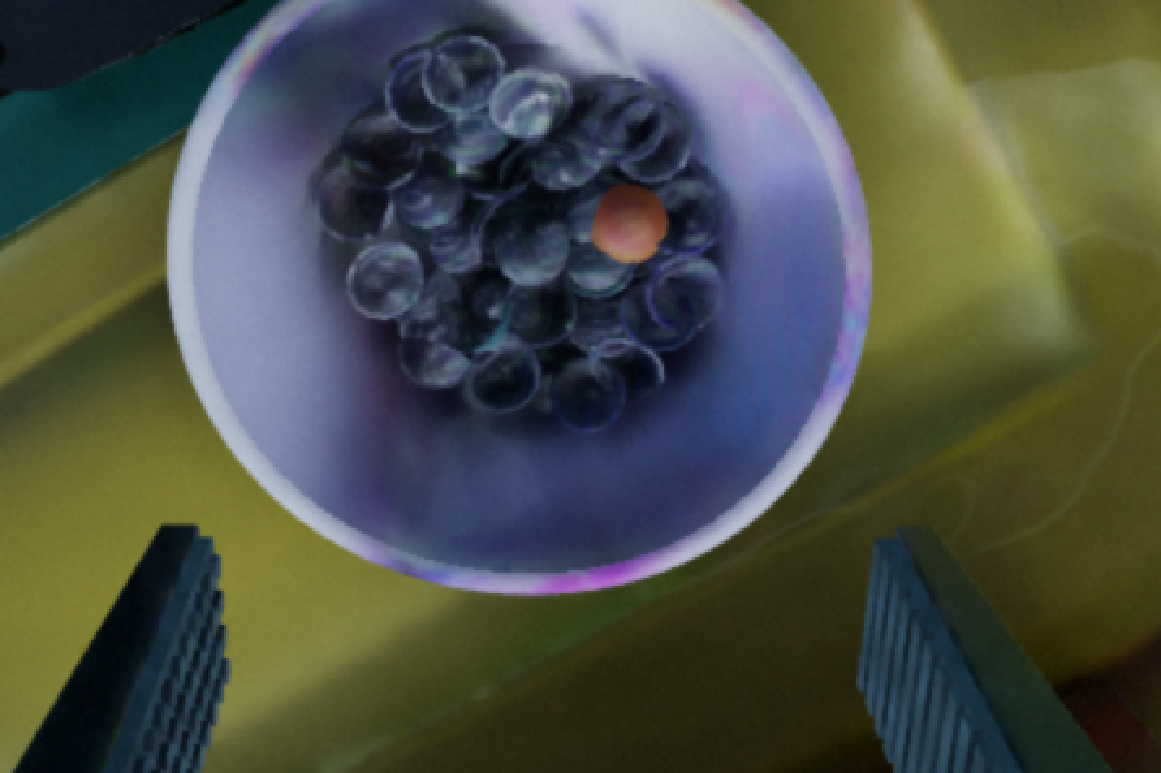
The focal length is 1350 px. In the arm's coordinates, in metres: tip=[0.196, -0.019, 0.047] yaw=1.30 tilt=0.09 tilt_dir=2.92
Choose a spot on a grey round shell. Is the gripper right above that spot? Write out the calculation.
Grey round shell: at (532, 92)
Spot straight below the gripper: (529, 343)
Offset right in the image ≈ 0.000 m
Offset up in the image ≈ 0.051 m
Image right, in the arm's axes = (cos(yaw), sin(yaw)) = (cos(1.30), sin(1.30)) = (0.267, 0.964)
Image up, in the arm's axes = (-sin(yaw), cos(yaw)) = (-0.964, 0.267)
Move = offset right * image right + offset up * image up = 0.000 * (0.267, 0.964) + 0.051 * (-0.964, 0.267) = (-0.049, 0.014) m
New position = tip + move = (0.196, -0.019) + (-0.049, 0.014) = (0.147, -0.005) m
Distance to move = sqrt((-0.049)^2 + 0.014^2) = 0.051 m
Lined up (within 0.02 m)? 0.051 >= 0.02, so no
